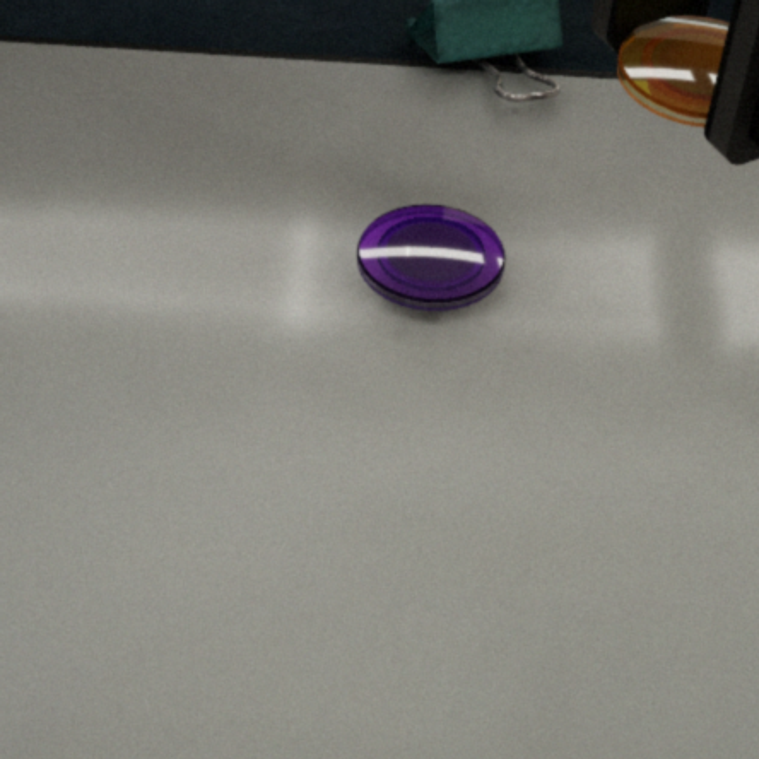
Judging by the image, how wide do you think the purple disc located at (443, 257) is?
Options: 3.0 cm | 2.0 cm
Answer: 3.0 cm
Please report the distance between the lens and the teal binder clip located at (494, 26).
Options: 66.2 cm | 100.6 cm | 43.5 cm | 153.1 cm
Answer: 43.5 cm
